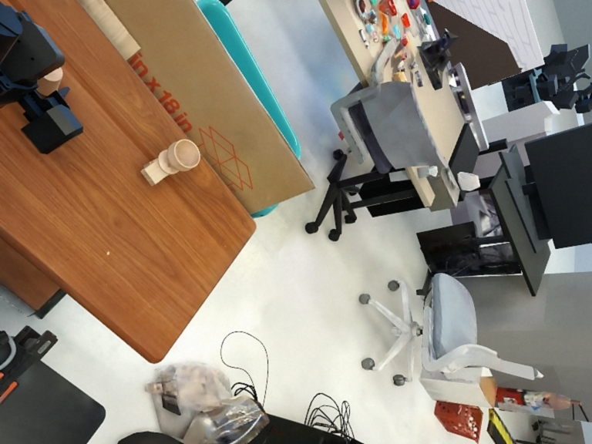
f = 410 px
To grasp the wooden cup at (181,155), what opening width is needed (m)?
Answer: ~0.046 metres.
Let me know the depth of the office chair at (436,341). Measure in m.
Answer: ~2.041 metres.
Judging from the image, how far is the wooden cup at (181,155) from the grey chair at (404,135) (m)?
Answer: ~1.170 metres.
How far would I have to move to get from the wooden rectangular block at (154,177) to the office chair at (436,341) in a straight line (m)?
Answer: ~1.805 metres.
